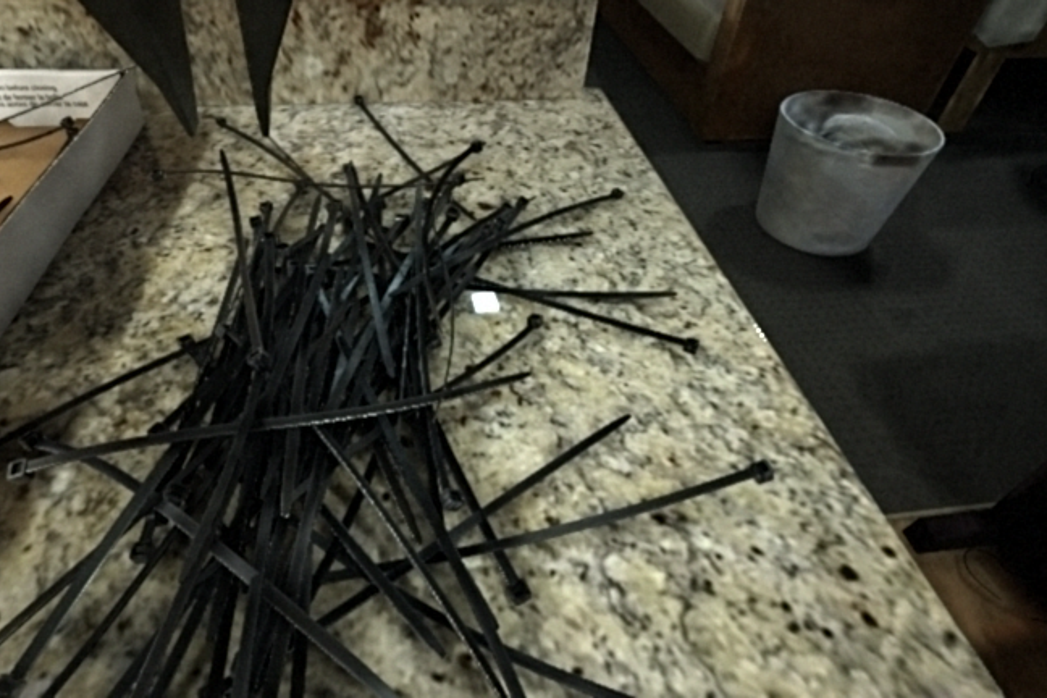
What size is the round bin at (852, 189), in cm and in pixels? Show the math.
True size: about 49.0 cm
Edges: (831, 254), (868, 95)
Size in the image = sqrt((868 - 831)^2 + (254 - 95)^2) = 163 px
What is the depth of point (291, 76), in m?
0.489
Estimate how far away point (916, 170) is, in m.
1.665
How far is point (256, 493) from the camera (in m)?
0.245
